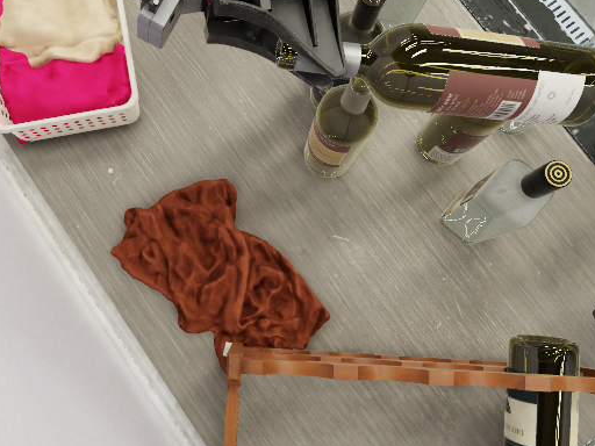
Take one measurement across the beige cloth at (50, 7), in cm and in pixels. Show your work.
Real size ≈ 16.2 cm
Endpoints: (2, 13), (114, 1)
Apparent size = √((114 − 2)² + (13 − 1)²) = 113 px
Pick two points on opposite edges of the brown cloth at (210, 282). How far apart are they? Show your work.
Real size ≈ 16.0 cm
Endpoints: (176, 308), (266, 241)
Apparent size = √((266 − 176)² + (308 − 241)²) = 112 px
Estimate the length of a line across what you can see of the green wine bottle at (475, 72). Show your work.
Real size ≈ 7.3 cm
Endpoints: (470, 117), (480, 31)
Apparent size = √((480 − 470)² + (117 − 31)²) = 87 px
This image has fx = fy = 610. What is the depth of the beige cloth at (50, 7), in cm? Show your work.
Distance from the camera = focal length × real size / apparent size = 610 × 16.2 / 113 = 87.5 cm
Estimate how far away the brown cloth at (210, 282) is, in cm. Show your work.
Distance from the camera = focal length × real size / apparent size = 610 × 16.0 / 112 = 87.1 cm
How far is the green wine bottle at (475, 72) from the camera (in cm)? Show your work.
Distance from the camera = focal length × real size / apparent size = 610 × 7.3 / 87 = 51.2 cm
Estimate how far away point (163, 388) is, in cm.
88.1
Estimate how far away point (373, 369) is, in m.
0.629
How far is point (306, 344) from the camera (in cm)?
86.5
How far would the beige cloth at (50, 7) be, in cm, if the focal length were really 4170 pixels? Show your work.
Distance from the camera = focal length × real size / apparent size = 4170 × 16.2 / 113 = 597.8 cm
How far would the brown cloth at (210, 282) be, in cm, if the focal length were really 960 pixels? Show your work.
Distance from the camera = focal length × real size / apparent size = 960 × 16.0 / 112 = 137.1 cm
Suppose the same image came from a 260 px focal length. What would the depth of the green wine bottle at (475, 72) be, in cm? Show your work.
Distance from the camera = focal length × real size / apparent size = 260 × 7.3 / 87 = 21.8 cm
